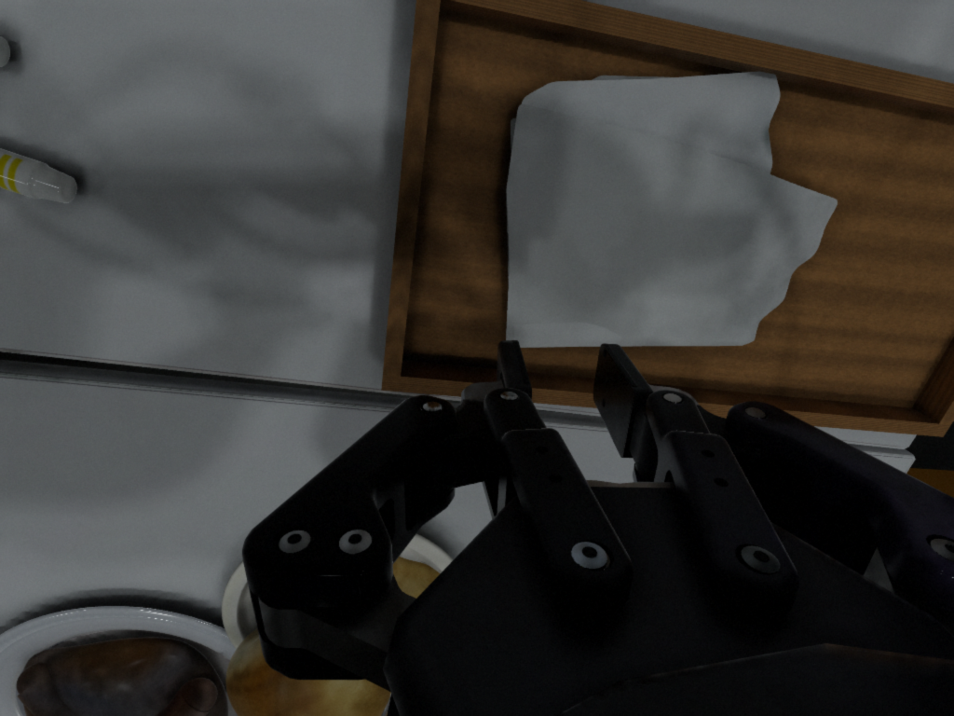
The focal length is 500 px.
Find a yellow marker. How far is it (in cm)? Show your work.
Location: (26, 171)
Opposite edges: (29, 196), (41, 162)
Size in pixels = √((41 - 29)² + (196 - 162)²) = 36 px
Actual size ≈ 1.4 cm
Depth = focal length × actual size / size in pixels = 500 × 1.4 / 36 = 19.4 cm
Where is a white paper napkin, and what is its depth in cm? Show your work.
Location: (681, 239)
Opposite edges: (506, 211), (835, 207)
Size in pixels = √((835 - 506)² + (211 - 207)²) = 329 px
Actual size ≈ 14.3 cm
Depth = focal length × actual size / size in pixels = 500 × 14.3 / 329 = 21.7 cm
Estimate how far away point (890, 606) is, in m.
0.076
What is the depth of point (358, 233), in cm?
22.4
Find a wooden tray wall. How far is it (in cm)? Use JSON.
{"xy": [902, 84], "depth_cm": 19.9}
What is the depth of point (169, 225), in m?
0.214
